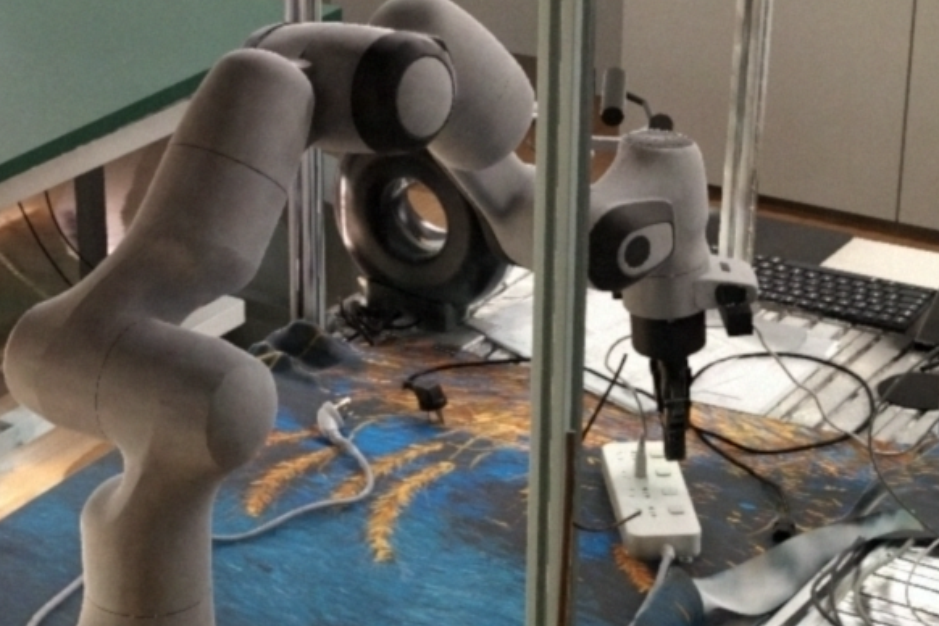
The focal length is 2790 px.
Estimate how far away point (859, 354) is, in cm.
320.7
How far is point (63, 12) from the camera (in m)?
4.477
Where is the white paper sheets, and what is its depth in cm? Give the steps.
Pixel: (733, 386)
Edge pixels: (706, 369), (790, 388)
Size in pixels = √((790 - 706)² + (388 - 369)²) = 86 px
Real size ≈ 9.7 cm
Distance = focal length · real size / size in pixels = 2790 · 9.7 / 86 = 314.7 cm
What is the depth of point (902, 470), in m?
2.765
